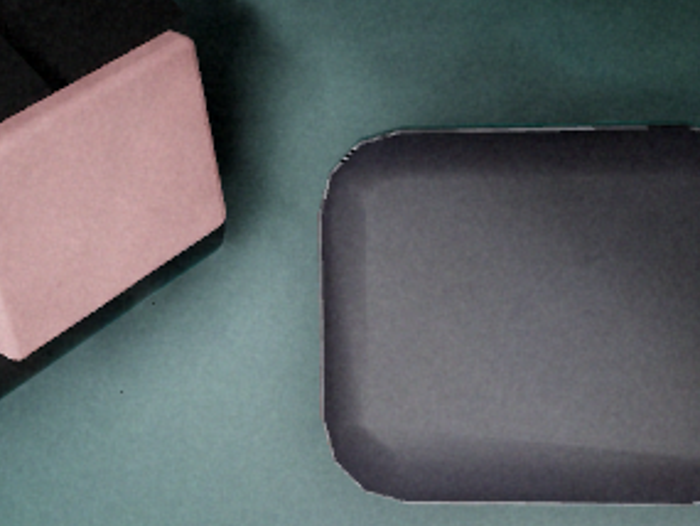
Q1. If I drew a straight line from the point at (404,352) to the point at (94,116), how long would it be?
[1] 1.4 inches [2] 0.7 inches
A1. [1]

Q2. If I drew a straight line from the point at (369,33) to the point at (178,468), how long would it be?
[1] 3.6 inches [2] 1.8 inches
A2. [2]

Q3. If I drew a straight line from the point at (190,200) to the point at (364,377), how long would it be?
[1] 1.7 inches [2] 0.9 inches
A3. [2]

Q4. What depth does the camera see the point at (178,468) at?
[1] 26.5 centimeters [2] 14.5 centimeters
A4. [2]

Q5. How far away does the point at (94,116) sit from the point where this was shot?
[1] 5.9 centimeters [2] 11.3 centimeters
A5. [2]

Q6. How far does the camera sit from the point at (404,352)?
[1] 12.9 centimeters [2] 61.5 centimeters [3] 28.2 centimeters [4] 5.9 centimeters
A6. [1]

